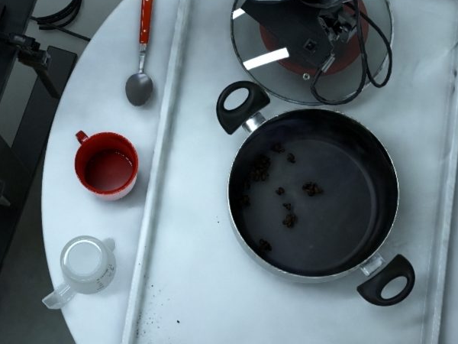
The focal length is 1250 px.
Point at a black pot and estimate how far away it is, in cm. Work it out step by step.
Position in the image: (351, 165)
Edges: (303, 107), (322, 282)
Size in pixels = sqrt((322 - 303)**2 + (282 - 107)**2) = 176 px
Real size ~ 25.6 cm
Distance from the camera = focal length * real size / size in pixels = 1250 * 25.6 / 176 = 181.8 cm
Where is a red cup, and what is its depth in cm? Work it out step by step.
Position in the image: (113, 163)
Edges: (74, 165), (137, 165)
Size in pixels = 137 - 74 = 63 px
Real size ~ 9.0 cm
Distance from the camera = focal length * real size / size in pixels = 1250 * 9.0 / 63 = 178.6 cm
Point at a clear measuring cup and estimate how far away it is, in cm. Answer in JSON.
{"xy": [90, 257], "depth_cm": 176.1}
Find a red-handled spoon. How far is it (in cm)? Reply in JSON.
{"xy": [134, 83], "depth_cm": 190.1}
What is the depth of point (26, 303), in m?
2.572
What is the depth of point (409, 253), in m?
1.848
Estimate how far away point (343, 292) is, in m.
1.832
